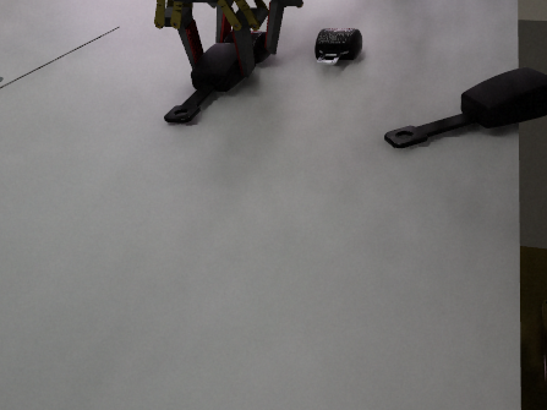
Q1. Identify the one closer to the camera: the spot at column 450, row 329 or the black seat belt buckle at column 217, row 59.
A) the black seat belt buckle at column 217, row 59
B) the spot at column 450, row 329
A1. B

Q2. Checking: how far is the spot at column 86, row 82 from my camera right now?
A) 71 centimeters
B) 152 centimeters
A2. A

Q3. In this image, is the short buckle extender at column 350, row 45 over 40 centimeters away from the camera?
A) No
B) Yes
A3. B

Q4. Of the two, the spot at column 310, row 71 and the spot at column 430, row 409, which is closest to the camera?
A) the spot at column 310, row 71
B) the spot at column 430, row 409
A4. B

Q5. Which sits further from the lens, the spot at column 453, row 357 or the spot at column 36, row 59?
A) the spot at column 36, row 59
B) the spot at column 453, row 357
A5. A

Q6. Report the depth value at the spot at column 156, row 386.
A) 19 centimeters
B) 30 centimeters
C) 49 centimeters
D) 80 centimeters
A6. B

Q7. Judging from the image, how far is the short buckle extender at column 350, row 45 from the black seat belt buckle at column 217, row 59?
A) 29 centimeters
B) 55 centimeters
C) 16 centimeters
A7. C

